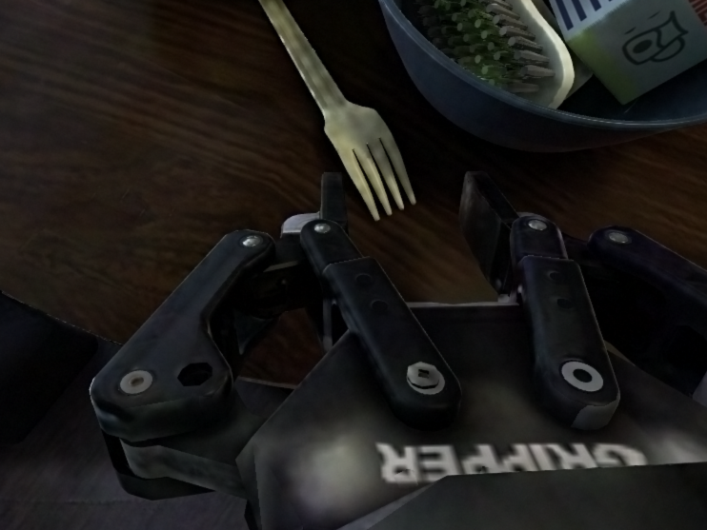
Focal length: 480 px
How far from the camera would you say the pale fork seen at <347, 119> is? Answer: 20.9 cm
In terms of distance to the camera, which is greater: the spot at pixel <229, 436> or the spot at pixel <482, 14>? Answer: The spot at pixel <482, 14>
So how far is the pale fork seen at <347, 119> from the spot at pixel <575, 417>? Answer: 16.4 cm
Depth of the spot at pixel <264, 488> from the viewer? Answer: 7.1 cm
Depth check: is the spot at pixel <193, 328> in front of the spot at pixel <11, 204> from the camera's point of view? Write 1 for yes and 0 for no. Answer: 1
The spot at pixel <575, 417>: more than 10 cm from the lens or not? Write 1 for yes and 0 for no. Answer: 0
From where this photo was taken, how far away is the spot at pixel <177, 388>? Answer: 8.0 cm
